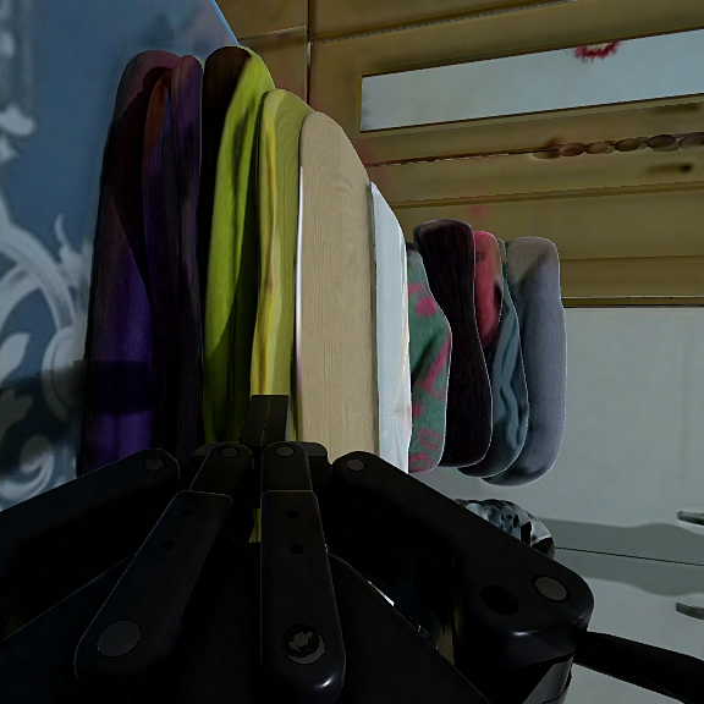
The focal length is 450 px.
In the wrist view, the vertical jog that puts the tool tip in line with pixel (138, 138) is 105 mm up.
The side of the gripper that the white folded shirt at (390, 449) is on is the right.
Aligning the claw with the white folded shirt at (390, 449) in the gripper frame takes 70 mm right and 88 mm down.
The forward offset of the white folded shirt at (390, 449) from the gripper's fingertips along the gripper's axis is 126 mm.
